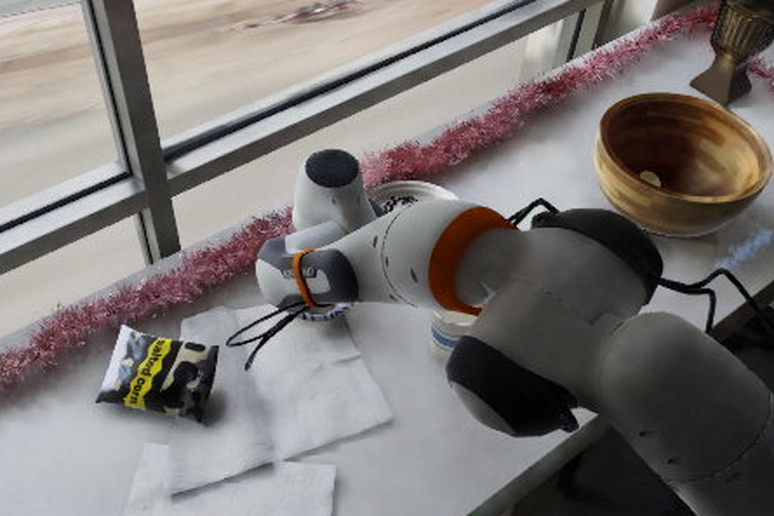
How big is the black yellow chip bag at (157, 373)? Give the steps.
True size ≈ 16.0 cm
Edges: (109, 363), (211, 386)
Size in the image = √((211 - 109)² + (386 - 363)²) = 105 px
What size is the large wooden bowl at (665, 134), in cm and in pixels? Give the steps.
True size ≈ 29.4 cm
Edges: (595, 165), (773, 165)
Size in the image = 773 - 595 = 178 px
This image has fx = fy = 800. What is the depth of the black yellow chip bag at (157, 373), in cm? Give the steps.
Depth = focal length · true size / size in the image = 800 · 16.0 / 105 = 121.9 cm
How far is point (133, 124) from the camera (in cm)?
130.7
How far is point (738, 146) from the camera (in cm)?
146.0
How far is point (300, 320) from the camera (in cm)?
130.7
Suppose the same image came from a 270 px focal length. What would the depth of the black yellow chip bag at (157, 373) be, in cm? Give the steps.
Depth = focal length · true size / size in the image = 270 · 16.0 / 105 = 41.1 cm
